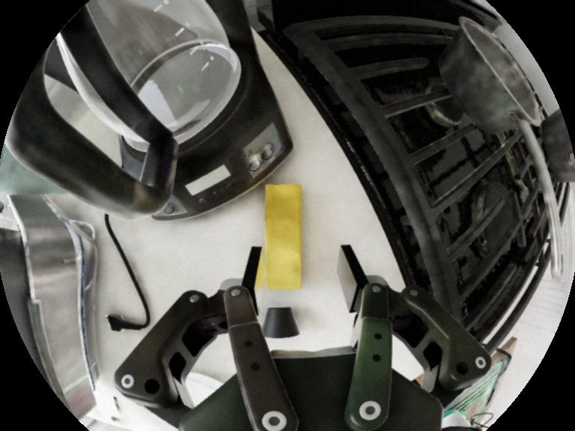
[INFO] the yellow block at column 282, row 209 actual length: 0.08 metres
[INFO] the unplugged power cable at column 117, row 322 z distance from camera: 0.16 metres
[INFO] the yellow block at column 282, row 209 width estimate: 0.03 metres
